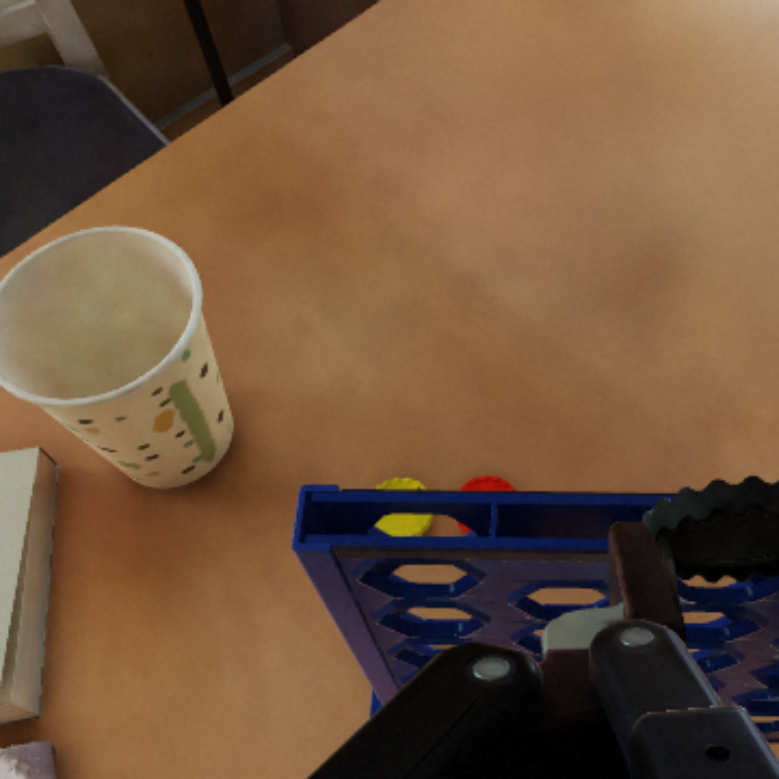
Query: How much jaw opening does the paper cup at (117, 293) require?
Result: 4.5 inches
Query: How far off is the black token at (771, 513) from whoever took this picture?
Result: 5.9 inches
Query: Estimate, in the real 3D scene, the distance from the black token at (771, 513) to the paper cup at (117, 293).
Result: 15.0 inches
